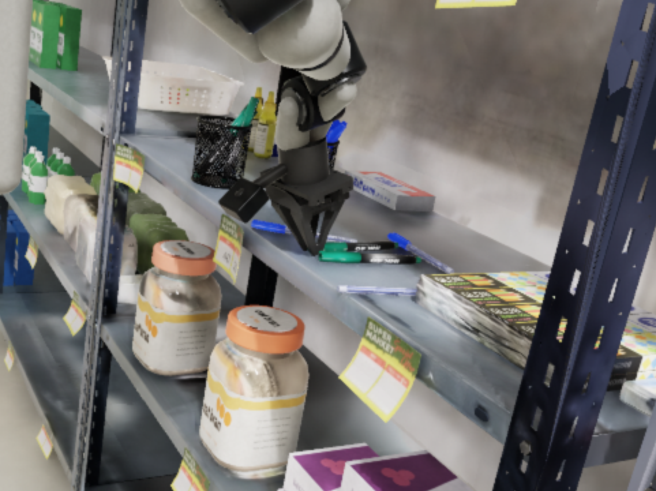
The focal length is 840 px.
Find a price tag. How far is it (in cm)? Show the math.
Location: (386, 359)
Edge pixels: (360, 397), (399, 338)
Size in the image = √((399 - 360)² + (397 - 338)²) = 71 px
Physical size ≈ 7.3 cm
Depth = focal length · physical size / size in the image = 840 · 7.3 / 71 = 86.4 cm
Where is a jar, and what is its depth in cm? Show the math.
Location: (262, 390)
Edge pixels: (241, 471), (262, 353)
Size in the image = √((262 - 241)² + (471 - 353)²) = 120 px
Physical size ≈ 18.0 cm
Depth = focal length · physical size / size in the image = 840 · 18.0 / 120 = 126.0 cm
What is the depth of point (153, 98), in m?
1.857
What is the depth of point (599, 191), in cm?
115.3
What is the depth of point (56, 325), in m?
2.632
